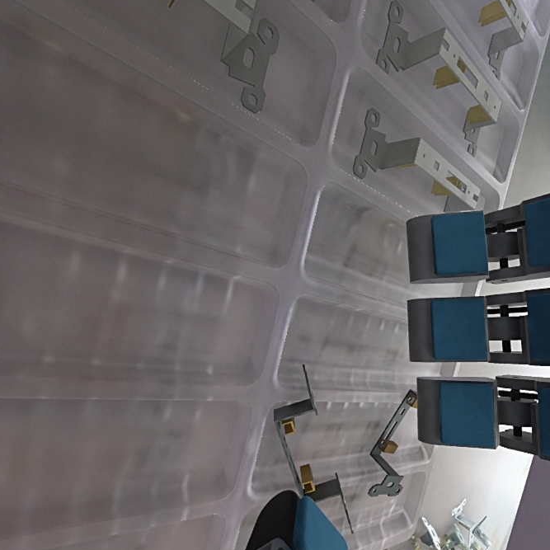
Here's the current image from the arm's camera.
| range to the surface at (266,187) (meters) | 0.15 |
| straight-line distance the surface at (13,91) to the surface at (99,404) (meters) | 0.10 |
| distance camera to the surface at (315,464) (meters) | 0.18 |
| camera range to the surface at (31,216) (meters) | 0.11 |
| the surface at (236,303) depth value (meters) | 0.15 |
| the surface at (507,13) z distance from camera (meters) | 0.19 |
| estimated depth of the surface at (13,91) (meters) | 0.11 |
